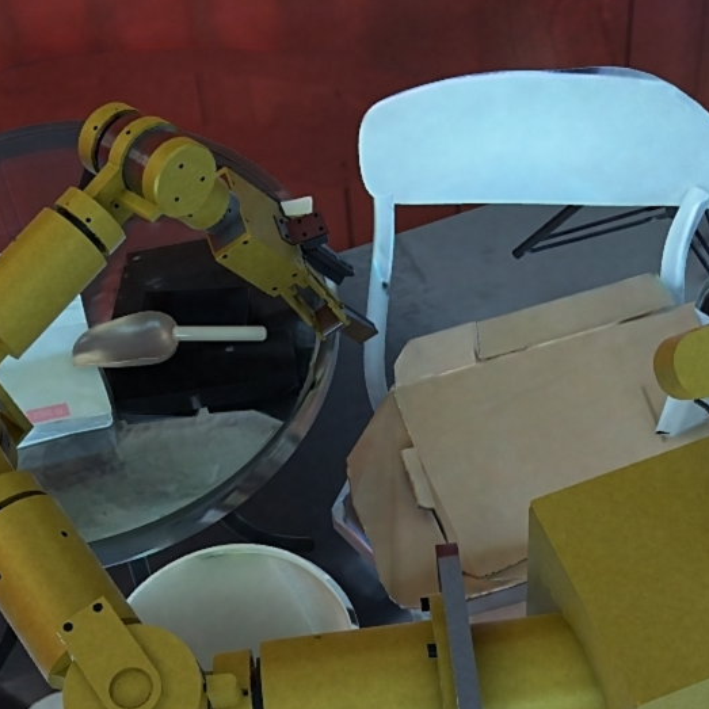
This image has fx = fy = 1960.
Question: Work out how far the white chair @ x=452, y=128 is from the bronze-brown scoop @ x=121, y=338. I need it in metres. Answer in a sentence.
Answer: I get 0.5 m.

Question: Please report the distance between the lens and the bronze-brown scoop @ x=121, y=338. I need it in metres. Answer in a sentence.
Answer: The camera is 2.0 m from the bronze-brown scoop @ x=121, y=338.

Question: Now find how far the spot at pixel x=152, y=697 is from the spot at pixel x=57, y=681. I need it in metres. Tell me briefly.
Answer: Estimated: 0.2 m.

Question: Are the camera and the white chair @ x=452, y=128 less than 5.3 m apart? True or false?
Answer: True

